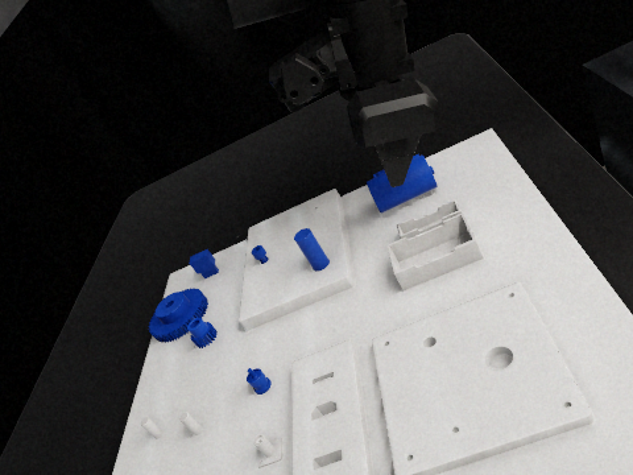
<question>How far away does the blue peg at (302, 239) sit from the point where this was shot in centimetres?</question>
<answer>roughly 46.7 centimeters</answer>
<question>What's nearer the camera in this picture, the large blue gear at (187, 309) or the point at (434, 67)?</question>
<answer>the large blue gear at (187, 309)</answer>
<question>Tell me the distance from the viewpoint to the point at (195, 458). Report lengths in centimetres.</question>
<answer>roughly 40.5 centimeters</answer>
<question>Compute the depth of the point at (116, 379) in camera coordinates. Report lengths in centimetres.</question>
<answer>roughly 54.2 centimeters</answer>
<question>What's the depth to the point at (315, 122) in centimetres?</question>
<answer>roughly 80.4 centimeters</answer>
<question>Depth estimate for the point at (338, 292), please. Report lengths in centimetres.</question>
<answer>roughly 47.0 centimeters</answer>
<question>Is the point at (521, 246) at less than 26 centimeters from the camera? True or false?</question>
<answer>false</answer>
